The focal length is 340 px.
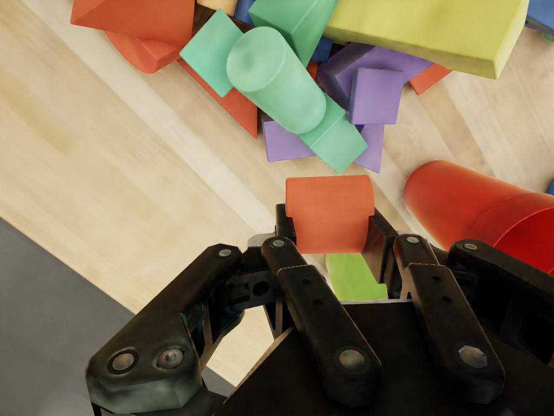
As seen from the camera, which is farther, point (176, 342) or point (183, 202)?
point (183, 202)

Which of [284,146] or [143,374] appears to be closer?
[143,374]

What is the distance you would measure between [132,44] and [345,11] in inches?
5.70

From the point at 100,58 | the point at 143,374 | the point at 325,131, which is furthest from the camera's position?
the point at 100,58

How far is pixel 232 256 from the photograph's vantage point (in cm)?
11.2

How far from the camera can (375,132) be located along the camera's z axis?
30.1cm

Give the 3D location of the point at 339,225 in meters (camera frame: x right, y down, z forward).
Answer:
(0.027, 0.007, 0.148)

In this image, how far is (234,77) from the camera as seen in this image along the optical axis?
191 mm

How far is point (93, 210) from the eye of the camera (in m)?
0.344

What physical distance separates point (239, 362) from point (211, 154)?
275mm

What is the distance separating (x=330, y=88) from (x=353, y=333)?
0.243 m

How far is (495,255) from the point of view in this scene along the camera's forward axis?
0.370 feet

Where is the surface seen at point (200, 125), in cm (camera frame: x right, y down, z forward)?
(-7.2, -7.7, 32.0)

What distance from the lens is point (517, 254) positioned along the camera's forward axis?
0.954ft

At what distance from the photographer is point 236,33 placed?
0.209 metres

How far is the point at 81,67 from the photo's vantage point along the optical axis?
0.292 meters

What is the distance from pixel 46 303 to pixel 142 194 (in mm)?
1498
